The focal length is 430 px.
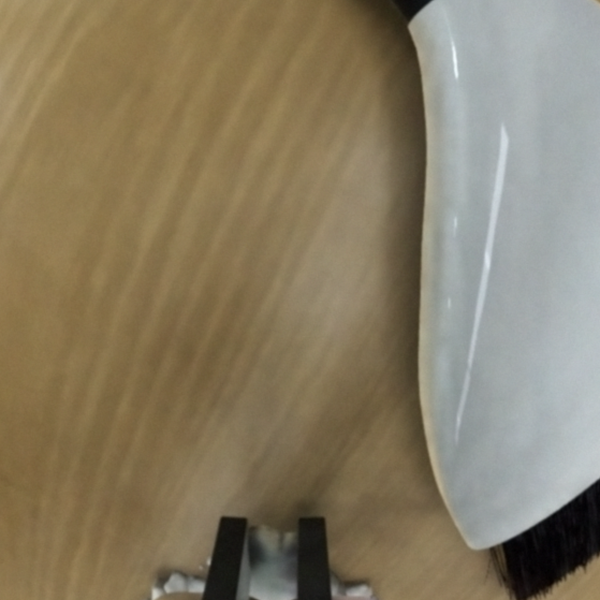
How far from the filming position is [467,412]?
82 millimetres

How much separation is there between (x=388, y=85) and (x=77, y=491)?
155 mm

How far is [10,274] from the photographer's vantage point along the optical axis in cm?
10.5

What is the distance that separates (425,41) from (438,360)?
0.063 m

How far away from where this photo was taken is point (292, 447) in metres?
0.117

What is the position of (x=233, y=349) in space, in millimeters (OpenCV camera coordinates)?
(-17, 13, 110)

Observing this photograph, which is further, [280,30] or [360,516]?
[360,516]

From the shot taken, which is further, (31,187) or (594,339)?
(31,187)

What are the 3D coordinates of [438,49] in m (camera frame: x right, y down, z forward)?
(0.026, -0.046, 0.067)

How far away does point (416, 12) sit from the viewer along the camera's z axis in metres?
0.068

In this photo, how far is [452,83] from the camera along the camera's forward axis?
0.219 ft

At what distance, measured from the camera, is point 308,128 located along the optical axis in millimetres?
98

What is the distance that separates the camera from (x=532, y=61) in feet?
0.204

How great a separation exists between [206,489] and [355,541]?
0.169 feet

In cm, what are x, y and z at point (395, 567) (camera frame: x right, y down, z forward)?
(3.3, 9.6, 13.0)

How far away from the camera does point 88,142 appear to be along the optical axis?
0.097 meters

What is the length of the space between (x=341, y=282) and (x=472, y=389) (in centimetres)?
4.2

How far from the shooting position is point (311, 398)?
0.113 m

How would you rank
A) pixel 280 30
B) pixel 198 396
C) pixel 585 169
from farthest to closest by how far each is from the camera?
pixel 198 396
pixel 280 30
pixel 585 169

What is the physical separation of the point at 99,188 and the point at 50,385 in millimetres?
61

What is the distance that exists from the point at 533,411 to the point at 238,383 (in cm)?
7.3

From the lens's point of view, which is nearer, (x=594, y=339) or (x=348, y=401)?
(x=594, y=339)

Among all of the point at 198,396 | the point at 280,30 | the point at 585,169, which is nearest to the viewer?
the point at 585,169
